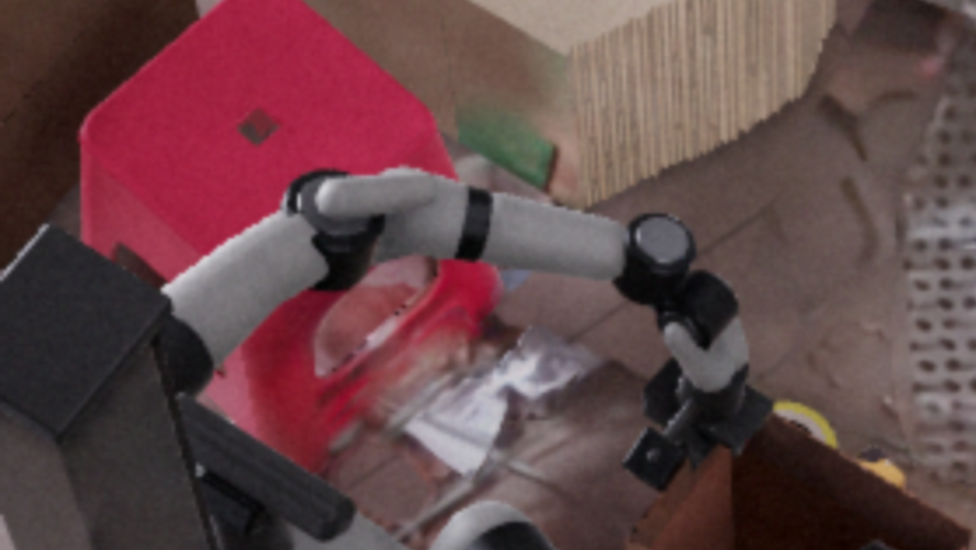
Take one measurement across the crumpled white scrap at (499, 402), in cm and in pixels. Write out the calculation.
Physical size ≈ 16.8 cm
Endpoints: (434, 455), (569, 347)
Apparent size = √((569 − 434)² + (455 − 347)²) = 173 px
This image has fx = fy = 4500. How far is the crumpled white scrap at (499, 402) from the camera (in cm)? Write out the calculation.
Depth = focal length × physical size / apparent size = 4500 × 16.8 / 173 = 437.0 cm
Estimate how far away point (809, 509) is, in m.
4.106
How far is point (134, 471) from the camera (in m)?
3.176
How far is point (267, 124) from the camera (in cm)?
452.5
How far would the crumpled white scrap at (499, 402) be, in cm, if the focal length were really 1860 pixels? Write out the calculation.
Depth = focal length × physical size / apparent size = 1860 × 16.8 / 173 = 180.6 cm
